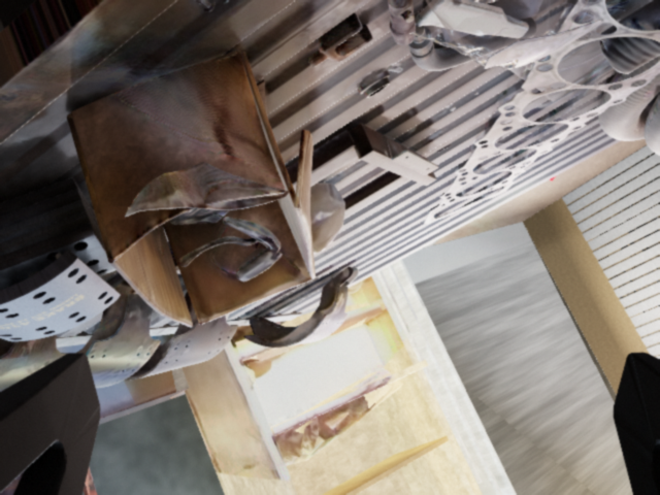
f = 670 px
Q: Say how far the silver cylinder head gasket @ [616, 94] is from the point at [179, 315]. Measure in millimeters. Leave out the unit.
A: 795
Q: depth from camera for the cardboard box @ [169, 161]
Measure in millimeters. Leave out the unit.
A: 632
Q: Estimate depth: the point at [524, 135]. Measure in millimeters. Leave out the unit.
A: 1443
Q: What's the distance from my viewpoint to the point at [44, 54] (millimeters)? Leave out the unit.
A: 565
